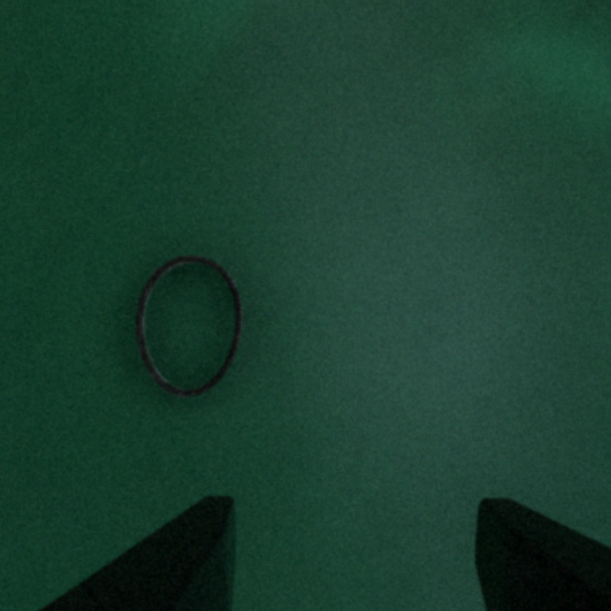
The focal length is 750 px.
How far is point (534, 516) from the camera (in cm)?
9.6
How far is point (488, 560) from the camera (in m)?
0.100
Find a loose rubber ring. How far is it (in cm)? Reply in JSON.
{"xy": [238, 309], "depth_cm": 15.7}
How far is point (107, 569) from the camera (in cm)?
7.7
